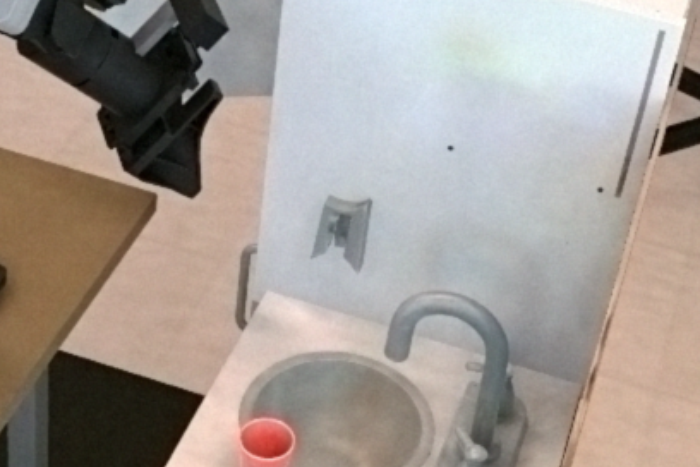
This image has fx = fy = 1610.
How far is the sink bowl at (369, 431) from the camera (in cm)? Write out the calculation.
True size ≈ 16.3 cm
Edge pixels: (238, 424), (433, 424)
Apparent size = 433 − 238 = 195 px
Depth = focal length × true size ÷ apparent size = 1610 × 16.3 ÷ 195 = 134.6 cm
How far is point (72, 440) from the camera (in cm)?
193.9
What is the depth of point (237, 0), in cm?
154.5
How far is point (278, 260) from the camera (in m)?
1.44
